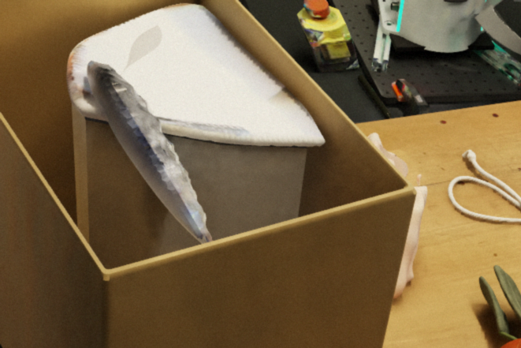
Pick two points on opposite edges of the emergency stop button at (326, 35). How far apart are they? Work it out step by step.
True size ≈ 7.1 cm
Edge pixels: (307, 42), (347, 28)
Apparent size = √((347 − 307)² + (42 − 28)²) = 42 px
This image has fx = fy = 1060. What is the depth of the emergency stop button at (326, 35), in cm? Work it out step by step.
Distance = focal length × true size / apparent size = 1060 × 7.1 / 42 = 179.2 cm
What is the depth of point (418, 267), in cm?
120.2
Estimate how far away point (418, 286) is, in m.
1.18
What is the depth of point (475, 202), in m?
1.30
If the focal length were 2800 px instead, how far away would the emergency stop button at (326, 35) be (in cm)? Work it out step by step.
Distance = focal length × true size / apparent size = 2800 × 7.1 / 42 = 473.3 cm
